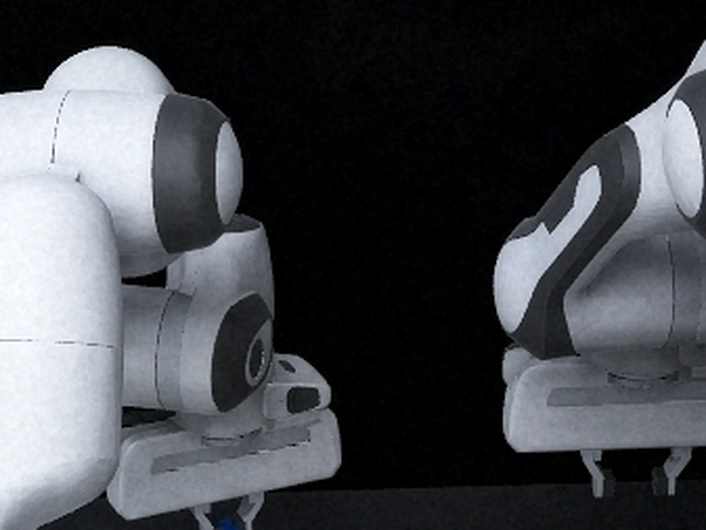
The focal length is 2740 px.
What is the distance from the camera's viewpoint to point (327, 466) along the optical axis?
231.3 cm

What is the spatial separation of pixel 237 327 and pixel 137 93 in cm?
38.5

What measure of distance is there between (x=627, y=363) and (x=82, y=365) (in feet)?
1.726

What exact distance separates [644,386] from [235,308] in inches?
12.73

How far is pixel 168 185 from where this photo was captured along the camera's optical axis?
172.6cm

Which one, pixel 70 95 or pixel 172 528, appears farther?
pixel 172 528

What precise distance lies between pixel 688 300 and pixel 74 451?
1.597 feet

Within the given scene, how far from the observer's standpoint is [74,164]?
1.730 metres

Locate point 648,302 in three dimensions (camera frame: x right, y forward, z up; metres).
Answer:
(0.204, 1.900, -0.026)

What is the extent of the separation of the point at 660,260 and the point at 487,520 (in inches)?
26.17

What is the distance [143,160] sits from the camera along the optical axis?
1.728 m

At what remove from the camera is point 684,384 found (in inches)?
81.31

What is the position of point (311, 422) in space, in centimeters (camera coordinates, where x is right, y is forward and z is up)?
(-3.5, 228.4, -13.1)

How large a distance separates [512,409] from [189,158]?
43.9 centimetres

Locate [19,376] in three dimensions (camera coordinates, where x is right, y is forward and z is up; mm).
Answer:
(-200, 1635, -67)

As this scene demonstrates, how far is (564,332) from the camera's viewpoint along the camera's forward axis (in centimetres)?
189.8

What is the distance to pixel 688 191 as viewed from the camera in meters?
1.536

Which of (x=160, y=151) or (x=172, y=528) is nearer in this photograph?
(x=160, y=151)

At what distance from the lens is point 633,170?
1746 millimetres

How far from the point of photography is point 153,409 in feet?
7.351
